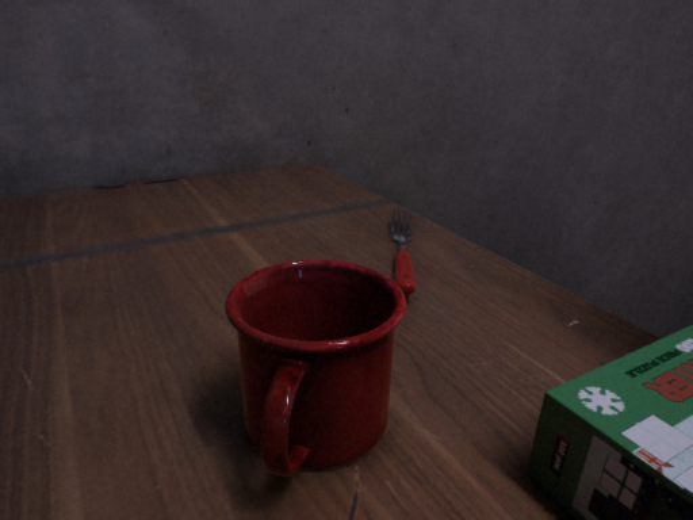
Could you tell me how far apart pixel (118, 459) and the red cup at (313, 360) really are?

0.123 meters

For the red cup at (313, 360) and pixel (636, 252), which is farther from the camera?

pixel (636, 252)

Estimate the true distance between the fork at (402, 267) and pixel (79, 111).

0.481 meters

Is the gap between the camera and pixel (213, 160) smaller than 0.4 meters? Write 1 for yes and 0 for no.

0

